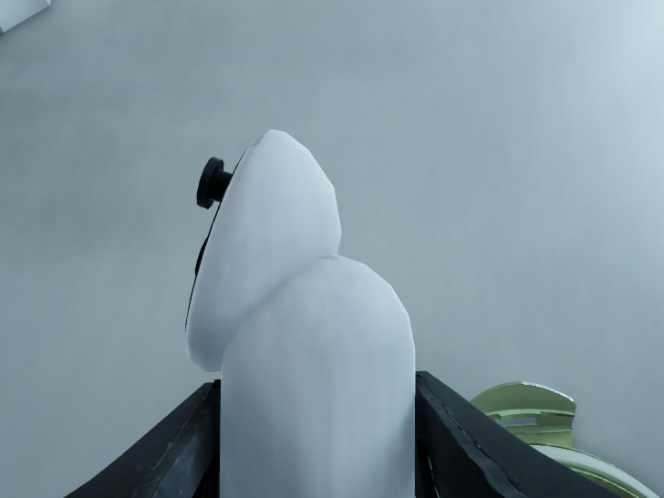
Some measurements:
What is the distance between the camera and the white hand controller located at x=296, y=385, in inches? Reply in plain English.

The white hand controller located at x=296, y=385 has a depth from the camera of 2.6 inches.

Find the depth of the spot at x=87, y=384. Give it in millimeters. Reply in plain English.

The camera is separated from the spot at x=87, y=384 by 190 millimeters.

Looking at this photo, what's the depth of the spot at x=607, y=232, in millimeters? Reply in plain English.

The spot at x=607, y=232 has a depth from the camera of 242 millimeters.

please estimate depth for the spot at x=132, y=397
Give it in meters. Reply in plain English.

In camera coordinates, the spot at x=132, y=397 has a depth of 0.190 meters.

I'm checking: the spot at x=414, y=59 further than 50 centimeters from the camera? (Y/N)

N.

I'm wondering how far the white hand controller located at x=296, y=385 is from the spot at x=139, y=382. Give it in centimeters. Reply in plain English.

The real-world distance between the spot at x=139, y=382 and the white hand controller located at x=296, y=385 is approximately 15.7 centimeters.

